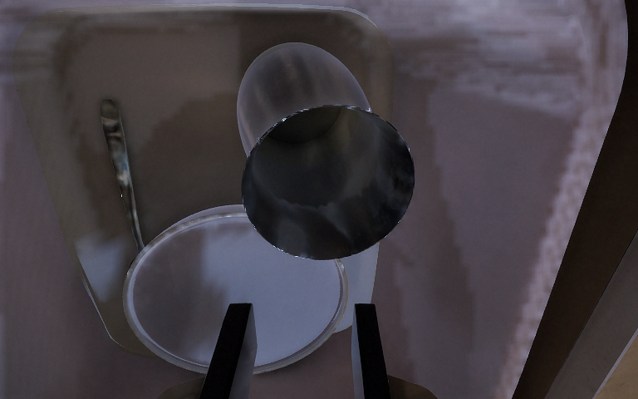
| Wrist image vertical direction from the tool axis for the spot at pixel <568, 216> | up |
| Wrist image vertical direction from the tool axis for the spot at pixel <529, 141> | up |
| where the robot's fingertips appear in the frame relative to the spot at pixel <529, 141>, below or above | below |
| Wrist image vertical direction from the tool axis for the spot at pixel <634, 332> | down |
